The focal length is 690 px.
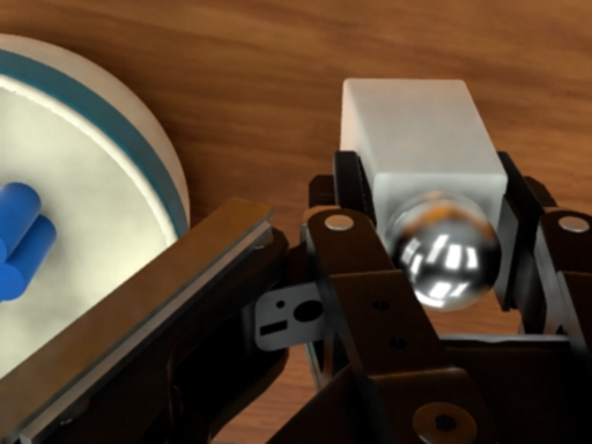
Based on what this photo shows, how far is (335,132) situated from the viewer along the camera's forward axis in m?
0.250

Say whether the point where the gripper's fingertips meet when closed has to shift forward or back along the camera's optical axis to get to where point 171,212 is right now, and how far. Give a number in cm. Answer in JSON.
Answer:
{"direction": "forward", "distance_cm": 2.6}

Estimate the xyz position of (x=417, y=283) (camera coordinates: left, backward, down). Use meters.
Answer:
(-0.024, -0.139, 0.012)

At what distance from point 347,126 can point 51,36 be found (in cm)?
11.2

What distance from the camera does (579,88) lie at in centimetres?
24.1

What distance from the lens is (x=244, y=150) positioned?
254 mm

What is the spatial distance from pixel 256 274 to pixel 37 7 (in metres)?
0.159

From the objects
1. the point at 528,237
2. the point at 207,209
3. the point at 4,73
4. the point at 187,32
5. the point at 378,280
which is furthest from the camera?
the point at 207,209

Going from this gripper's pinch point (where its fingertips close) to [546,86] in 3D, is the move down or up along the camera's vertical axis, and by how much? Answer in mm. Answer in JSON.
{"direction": "up", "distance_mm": 39}

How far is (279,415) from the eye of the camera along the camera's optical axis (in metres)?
0.318

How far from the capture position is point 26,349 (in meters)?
0.269

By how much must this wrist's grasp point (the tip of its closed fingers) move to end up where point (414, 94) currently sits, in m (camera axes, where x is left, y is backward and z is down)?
(-0.001, -0.012, -0.027)

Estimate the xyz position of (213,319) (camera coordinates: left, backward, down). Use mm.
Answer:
(13, -110, 16)

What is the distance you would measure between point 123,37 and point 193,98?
0.102 feet

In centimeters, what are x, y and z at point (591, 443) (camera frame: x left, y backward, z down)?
(-3.7, -8.7, 2.8)

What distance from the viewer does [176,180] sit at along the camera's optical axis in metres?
0.227

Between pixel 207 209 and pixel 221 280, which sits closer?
pixel 221 280

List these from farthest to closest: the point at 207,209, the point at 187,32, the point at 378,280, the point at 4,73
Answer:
the point at 207,209 > the point at 187,32 > the point at 4,73 > the point at 378,280

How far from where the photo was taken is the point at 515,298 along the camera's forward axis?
5.74 inches

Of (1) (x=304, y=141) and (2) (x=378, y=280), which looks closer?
(2) (x=378, y=280)

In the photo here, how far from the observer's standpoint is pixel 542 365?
0.101 m

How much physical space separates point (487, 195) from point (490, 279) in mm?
20

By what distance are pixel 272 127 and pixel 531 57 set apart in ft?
0.303

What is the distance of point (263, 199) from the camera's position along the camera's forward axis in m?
0.264

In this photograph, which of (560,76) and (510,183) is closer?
(510,183)

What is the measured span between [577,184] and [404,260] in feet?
0.487

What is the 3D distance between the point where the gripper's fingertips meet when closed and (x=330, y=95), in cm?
7.8
